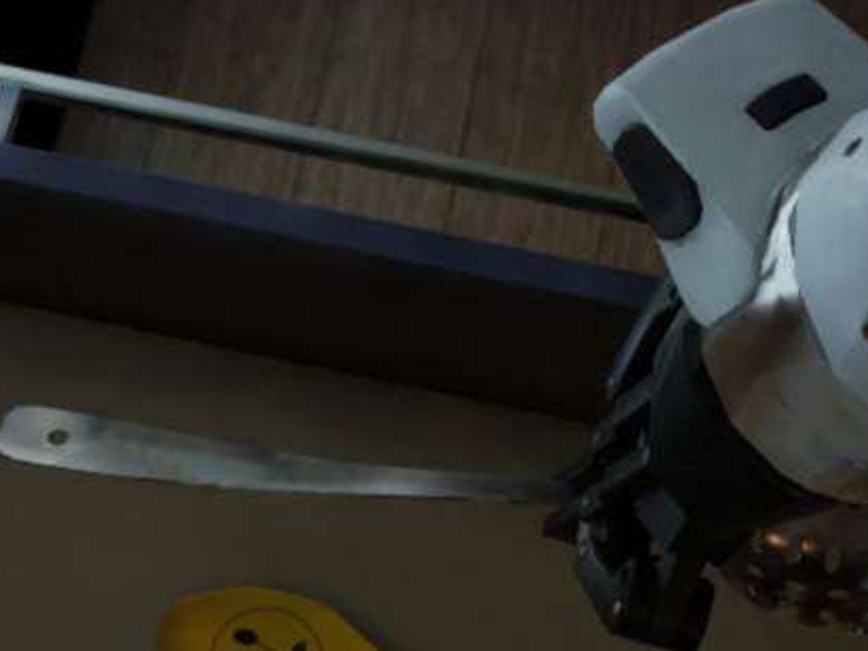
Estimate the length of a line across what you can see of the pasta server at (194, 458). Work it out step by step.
Real size ≈ 19.2 cm
Endpoints: (0, 431), (507, 503)
Size in the image = √((507 - 0)² + (503 - 431)²) = 512 px
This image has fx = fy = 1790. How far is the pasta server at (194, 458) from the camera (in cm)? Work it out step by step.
Depth = focal length · real size / size in the image = 1790 · 19.2 / 512 = 67.1 cm
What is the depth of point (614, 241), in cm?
159.4
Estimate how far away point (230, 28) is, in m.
1.644
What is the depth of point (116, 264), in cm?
73.1
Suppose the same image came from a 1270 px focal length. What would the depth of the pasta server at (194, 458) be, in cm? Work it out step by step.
Depth = focal length · real size / size in the image = 1270 · 19.2 / 512 = 47.6 cm
